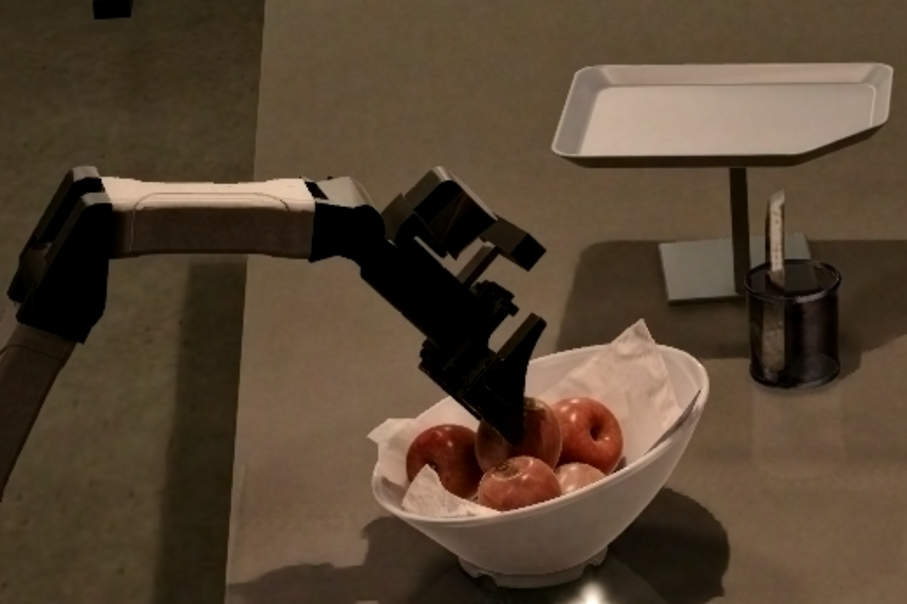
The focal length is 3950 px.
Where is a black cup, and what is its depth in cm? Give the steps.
Pixel: (811, 324)
Edges: (792, 259), (792, 390)
Apparent size = 390 − 259 = 131 px
Physical size ≈ 13.8 cm
Distance = focal length × physical size ÷ apparent size = 3950 × 13.8 ÷ 131 = 416.1 cm
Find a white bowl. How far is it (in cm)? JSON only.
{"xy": [603, 512], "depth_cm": 348.3}
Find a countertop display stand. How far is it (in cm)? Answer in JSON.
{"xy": [641, 114], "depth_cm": 399.8}
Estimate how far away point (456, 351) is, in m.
3.513
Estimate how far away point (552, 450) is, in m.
3.566
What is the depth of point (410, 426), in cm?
367.7
